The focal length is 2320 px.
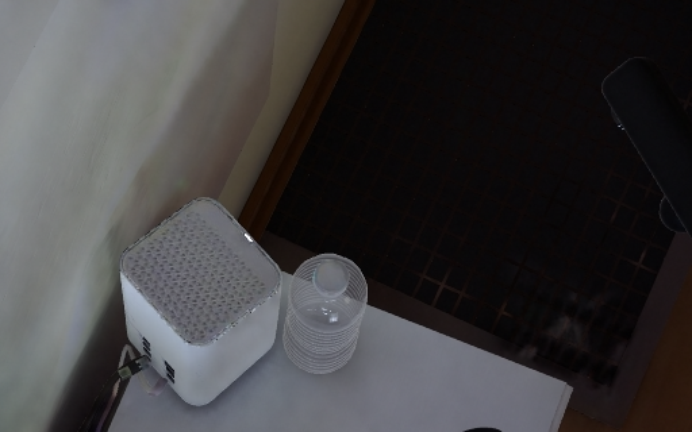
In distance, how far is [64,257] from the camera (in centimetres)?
173.5

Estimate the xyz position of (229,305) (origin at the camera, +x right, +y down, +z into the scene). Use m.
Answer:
(-0.092, 0.071, 1.832)

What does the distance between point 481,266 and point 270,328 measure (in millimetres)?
813

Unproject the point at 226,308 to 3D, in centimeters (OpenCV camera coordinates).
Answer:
(-9.4, 7.3, 183.0)

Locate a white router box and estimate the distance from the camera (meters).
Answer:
[192, 316], 1.819 meters

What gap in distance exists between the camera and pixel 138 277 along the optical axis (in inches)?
71.76

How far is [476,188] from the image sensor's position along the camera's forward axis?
2.760 metres

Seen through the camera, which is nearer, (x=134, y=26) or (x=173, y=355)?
(x=134, y=26)

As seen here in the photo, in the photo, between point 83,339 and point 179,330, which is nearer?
point 179,330

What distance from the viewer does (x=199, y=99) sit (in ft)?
6.660

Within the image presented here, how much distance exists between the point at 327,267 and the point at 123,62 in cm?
29.9

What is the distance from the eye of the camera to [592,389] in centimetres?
268.6

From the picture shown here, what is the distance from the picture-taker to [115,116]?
1.694 m

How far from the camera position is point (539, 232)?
274.7cm

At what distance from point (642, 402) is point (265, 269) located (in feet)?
3.098

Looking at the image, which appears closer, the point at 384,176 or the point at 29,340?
the point at 29,340

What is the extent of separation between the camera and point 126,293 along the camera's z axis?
1.860 metres

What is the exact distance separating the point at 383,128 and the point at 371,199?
91mm
